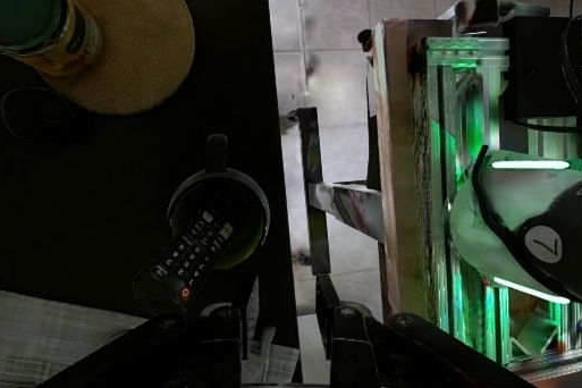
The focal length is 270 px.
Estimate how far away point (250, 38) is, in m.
0.351
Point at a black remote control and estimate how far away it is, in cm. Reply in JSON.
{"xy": [186, 249], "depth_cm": 22.5}
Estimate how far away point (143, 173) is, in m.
0.337
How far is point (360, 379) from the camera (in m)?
0.064
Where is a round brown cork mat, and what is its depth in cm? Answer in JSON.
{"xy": [143, 36], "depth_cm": 32.2}
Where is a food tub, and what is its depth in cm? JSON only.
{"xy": [73, 57], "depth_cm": 28.2}
